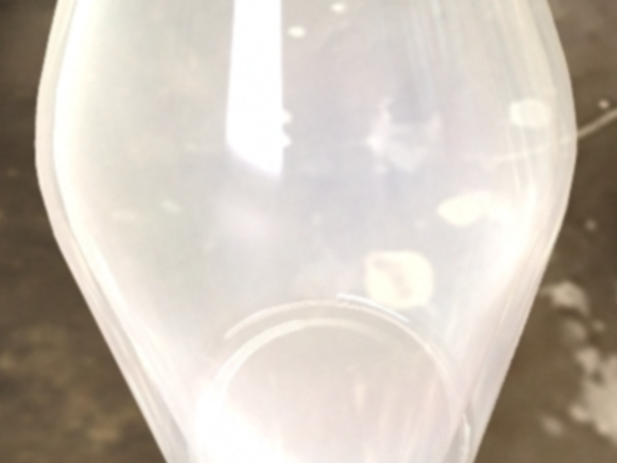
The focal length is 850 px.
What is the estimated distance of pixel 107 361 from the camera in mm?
218

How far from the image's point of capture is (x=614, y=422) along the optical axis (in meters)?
0.204

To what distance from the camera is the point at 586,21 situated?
28.3 cm

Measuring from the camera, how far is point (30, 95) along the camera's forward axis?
27.1cm

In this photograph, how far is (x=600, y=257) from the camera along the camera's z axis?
9.09 inches

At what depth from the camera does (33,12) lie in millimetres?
293

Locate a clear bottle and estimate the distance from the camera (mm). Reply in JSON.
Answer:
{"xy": [275, 12], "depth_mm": 71}

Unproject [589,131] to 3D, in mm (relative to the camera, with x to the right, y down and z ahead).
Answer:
(85, -30, 256)

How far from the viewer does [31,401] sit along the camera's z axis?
0.212 meters

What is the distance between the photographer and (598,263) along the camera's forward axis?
23.0cm
